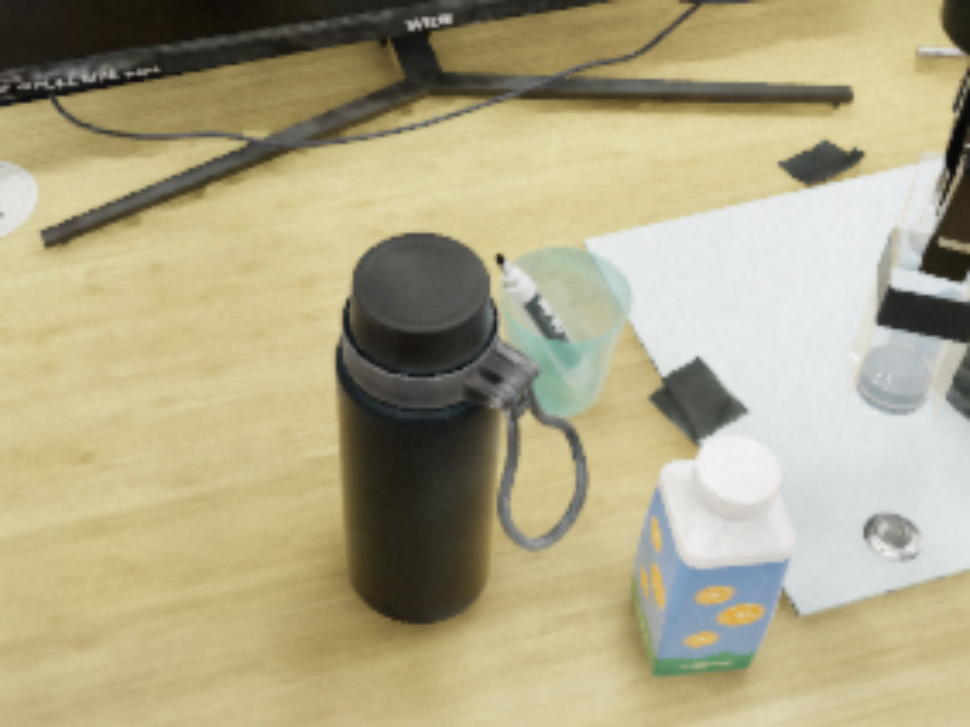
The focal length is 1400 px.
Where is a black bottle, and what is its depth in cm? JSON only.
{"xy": [440, 485], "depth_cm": 67.6}
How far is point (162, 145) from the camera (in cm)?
106.6
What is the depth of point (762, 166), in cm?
101.6
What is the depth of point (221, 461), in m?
0.854
